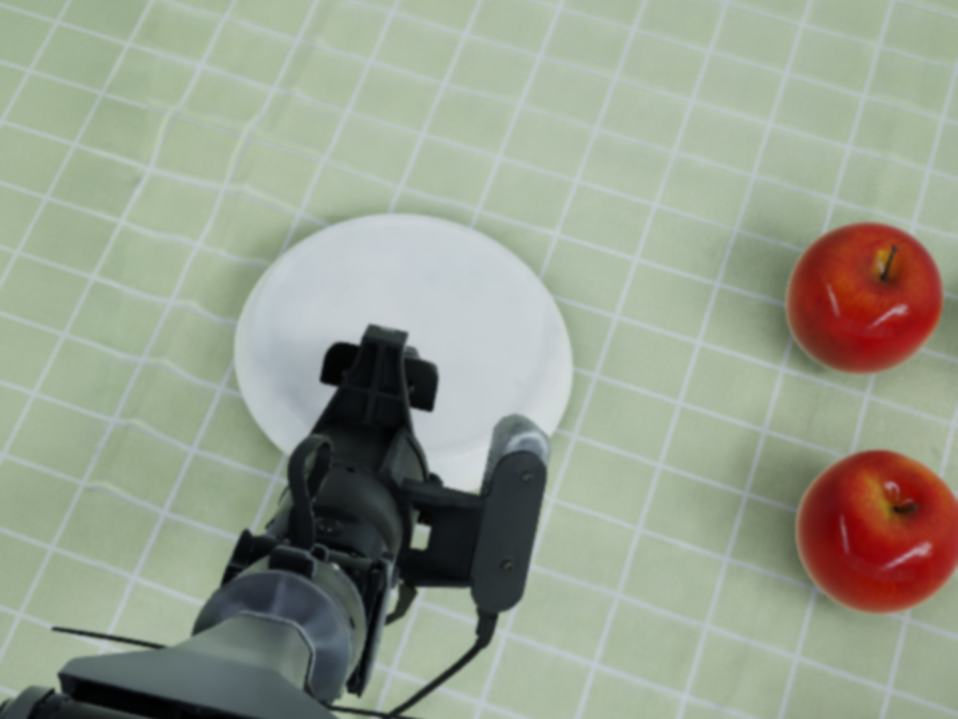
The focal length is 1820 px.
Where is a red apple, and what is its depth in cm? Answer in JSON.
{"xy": [900, 520], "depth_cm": 87.9}
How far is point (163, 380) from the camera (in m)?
0.996
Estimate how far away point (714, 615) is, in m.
0.931
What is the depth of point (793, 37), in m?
1.102
